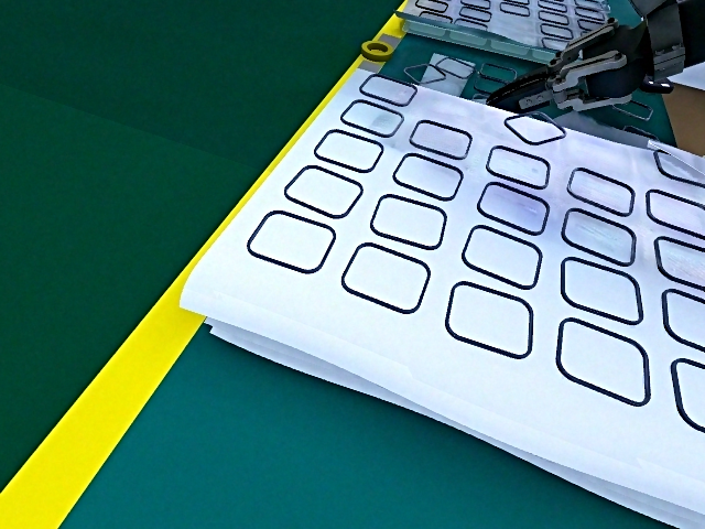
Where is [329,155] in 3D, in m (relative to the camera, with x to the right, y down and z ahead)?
(-0.015, -0.074, 0.273)

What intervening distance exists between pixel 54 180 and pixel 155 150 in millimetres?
77

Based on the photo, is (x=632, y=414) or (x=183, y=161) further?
(x=183, y=161)

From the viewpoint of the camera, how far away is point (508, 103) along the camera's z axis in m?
0.386

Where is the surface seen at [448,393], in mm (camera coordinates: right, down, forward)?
(44, 59, 183)

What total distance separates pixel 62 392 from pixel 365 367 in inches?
6.44

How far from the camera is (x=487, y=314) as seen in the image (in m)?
0.207

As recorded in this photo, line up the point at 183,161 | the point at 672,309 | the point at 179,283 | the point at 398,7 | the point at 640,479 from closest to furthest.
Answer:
the point at 640,479 < the point at 672,309 < the point at 179,283 < the point at 183,161 < the point at 398,7

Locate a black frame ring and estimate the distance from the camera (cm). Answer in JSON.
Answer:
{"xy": [531, 322], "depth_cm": 20.3}

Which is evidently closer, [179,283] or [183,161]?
[179,283]

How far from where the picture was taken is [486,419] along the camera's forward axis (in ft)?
0.589

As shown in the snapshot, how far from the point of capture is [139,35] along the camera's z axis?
0.457 metres

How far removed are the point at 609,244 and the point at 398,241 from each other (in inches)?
5.26

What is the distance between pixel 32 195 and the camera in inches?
11.65

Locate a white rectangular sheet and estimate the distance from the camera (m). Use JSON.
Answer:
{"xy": [507, 29], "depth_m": 0.535}

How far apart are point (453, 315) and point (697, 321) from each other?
137 mm

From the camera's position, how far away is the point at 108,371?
22.2 cm

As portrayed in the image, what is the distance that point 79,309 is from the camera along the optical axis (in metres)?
0.245

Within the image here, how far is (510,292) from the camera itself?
0.711 feet
